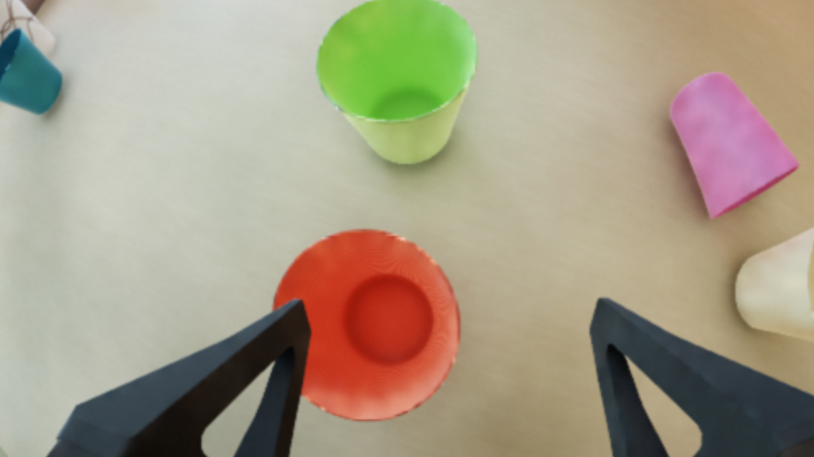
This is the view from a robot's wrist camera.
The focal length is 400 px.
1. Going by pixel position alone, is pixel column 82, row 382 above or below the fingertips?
below
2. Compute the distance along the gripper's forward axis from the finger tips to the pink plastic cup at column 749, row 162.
around 96 mm
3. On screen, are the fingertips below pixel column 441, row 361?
no
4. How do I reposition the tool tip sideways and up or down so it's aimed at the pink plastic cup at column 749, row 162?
right 181 mm and up 24 mm
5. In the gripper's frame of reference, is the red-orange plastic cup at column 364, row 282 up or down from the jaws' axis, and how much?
down 59 mm
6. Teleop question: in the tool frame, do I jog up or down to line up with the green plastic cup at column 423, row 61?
up
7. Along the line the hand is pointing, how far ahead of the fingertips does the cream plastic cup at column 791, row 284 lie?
around 43 mm
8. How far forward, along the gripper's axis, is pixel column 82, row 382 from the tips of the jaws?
around 37 mm
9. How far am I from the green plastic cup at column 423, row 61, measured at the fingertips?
around 169 mm
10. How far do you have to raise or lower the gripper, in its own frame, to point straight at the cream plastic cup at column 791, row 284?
down 28 mm
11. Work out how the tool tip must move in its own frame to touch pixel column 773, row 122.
right 297 mm, up 37 mm and forward 192 mm
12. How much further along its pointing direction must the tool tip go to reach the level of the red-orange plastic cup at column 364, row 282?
around 96 mm
